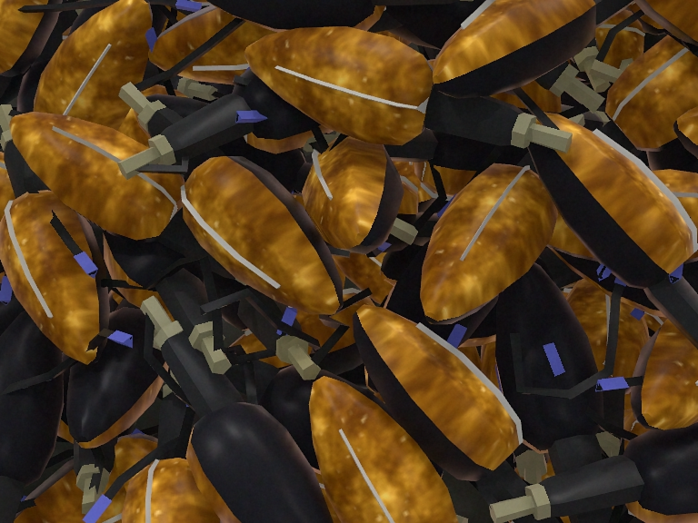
the surface at (519,502) observed depth: 43.8 cm
the surface at (68,39) observed depth: 52.4 cm
camera range to the surface at (560,357): 45.9 cm
the surface at (541,330) / the surface at (693,482) distance: 7.8 cm
sensor-to-surface at (693,482) distance: 43.5 cm
